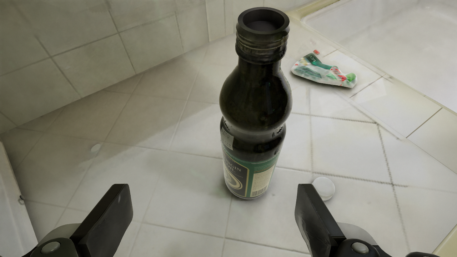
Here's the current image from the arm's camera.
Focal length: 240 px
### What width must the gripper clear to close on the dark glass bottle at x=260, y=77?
From the image, the width of the dark glass bottle at x=260, y=77 is estimated at 2.3 inches.

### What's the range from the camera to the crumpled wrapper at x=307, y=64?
The crumpled wrapper at x=307, y=64 has a depth from the camera of 18.2 inches.

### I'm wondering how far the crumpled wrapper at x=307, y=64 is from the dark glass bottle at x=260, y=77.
The 3D distance between the dark glass bottle at x=260, y=77 and the crumpled wrapper at x=307, y=64 comes to 13.1 inches.

